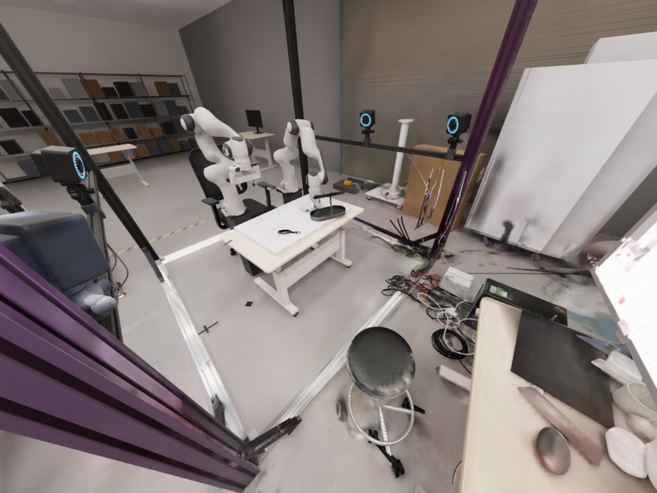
**Question:** Please tell me the depth of the black key holder stand at (327, 211) as seen from the camera.
**Answer:** Approximately 168.9 cm.

**Question:** How far away from the viewer does the stool at (385, 361) sit?
**Answer:** Approximately 90.8 cm.

**Question:** What's the distance to the pinkish-brown strip at (543, 404) from the camera position?
**Answer:** Approximately 60.2 cm.

**Question:** Distance from camera to the white board at (262, 226): does it exceed 300 cm? (Y/N)
**Answer:** N.

